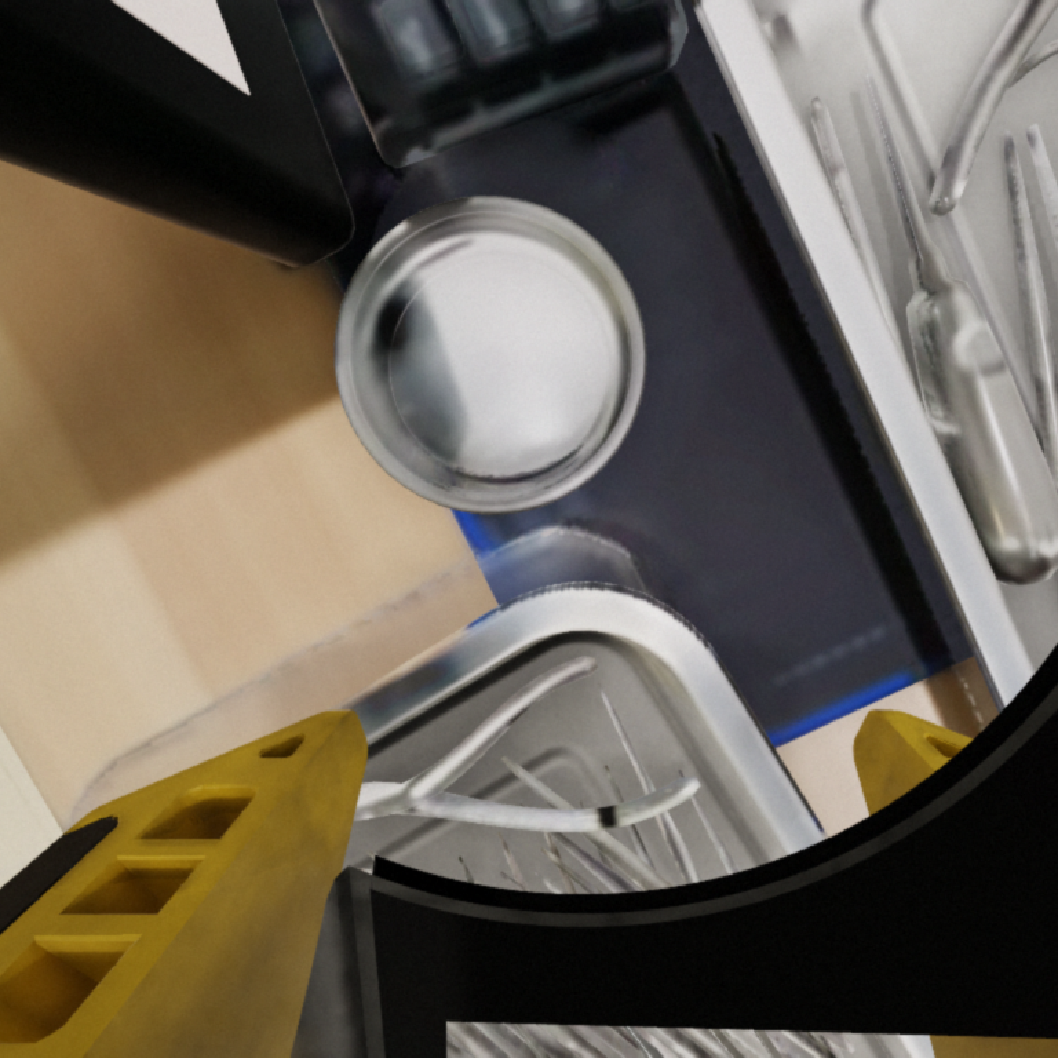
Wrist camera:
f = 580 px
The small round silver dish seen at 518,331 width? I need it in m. roughly 0.083 m
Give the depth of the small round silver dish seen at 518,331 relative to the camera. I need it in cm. roughly 16.8 cm
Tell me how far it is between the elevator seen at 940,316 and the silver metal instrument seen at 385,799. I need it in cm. roughly 20.9 cm
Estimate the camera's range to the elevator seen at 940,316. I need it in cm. roughly 15.5 cm
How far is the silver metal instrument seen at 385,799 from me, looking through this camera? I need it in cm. roughly 17.3 cm
